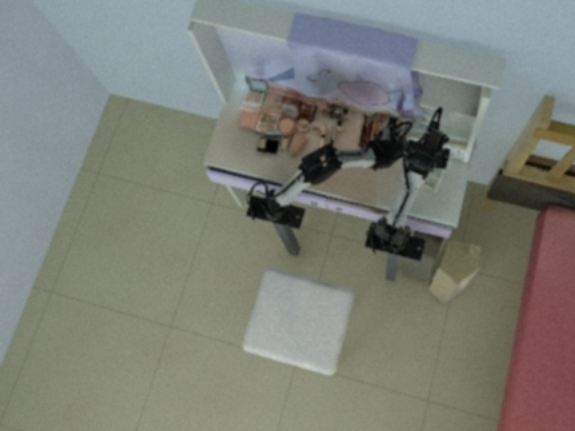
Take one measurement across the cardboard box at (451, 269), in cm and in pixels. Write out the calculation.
Actual size ≈ 14.7 cm
Edges: (437, 263), (470, 278)
Size in the image = √((470 − 437)² + (278 − 263)²) = 36 px
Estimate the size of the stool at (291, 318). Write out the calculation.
Actual size ≈ 37.7 cm
Edges: (253, 307), (345, 334)
Size in the image = √((345 − 253)² + (334 − 307)²) = 96 px
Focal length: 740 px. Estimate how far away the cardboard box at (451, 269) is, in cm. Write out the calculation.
Depth = focal length × actual size ÷ size in the image = 740 × 14.7 ÷ 36 = 302.2 cm
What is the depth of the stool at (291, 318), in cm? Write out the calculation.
Depth = focal length × actual size ÷ size in the image = 740 × 37.7 ÷ 96 = 290.6 cm
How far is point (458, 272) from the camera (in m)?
2.849
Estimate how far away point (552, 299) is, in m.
2.921
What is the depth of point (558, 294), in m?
2.927
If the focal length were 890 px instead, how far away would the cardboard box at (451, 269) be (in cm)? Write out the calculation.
Depth = focal length × actual size ÷ size in the image = 890 × 14.7 ÷ 36 = 363.4 cm
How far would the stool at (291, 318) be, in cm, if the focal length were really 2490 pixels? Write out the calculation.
Depth = focal length × actual size ÷ size in the image = 2490 × 37.7 ÷ 96 = 977.8 cm
